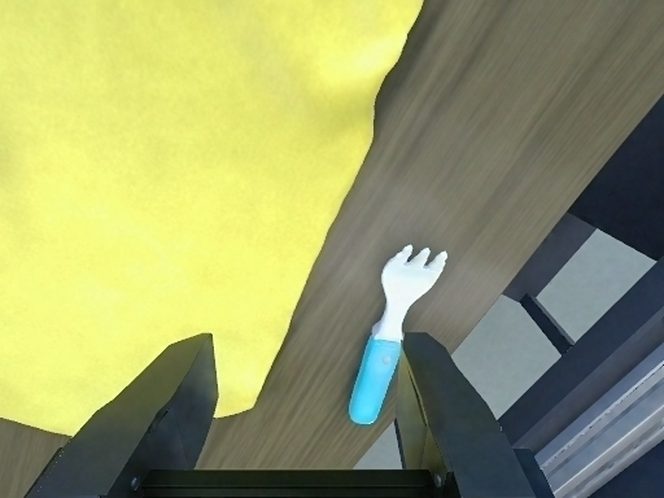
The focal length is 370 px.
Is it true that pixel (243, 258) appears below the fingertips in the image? No.
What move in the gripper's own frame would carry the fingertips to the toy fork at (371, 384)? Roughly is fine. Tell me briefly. It needs 0.03m to the right, 0.05m down and 0.04m forward.
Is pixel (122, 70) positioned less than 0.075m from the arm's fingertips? No
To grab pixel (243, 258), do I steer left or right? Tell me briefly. My answer: left.
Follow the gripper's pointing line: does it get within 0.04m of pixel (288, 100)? No
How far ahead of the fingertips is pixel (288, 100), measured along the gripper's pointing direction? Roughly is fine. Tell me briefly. Close to 0.04m.
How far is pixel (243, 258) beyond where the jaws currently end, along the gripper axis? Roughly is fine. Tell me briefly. Roughly 0.05m.
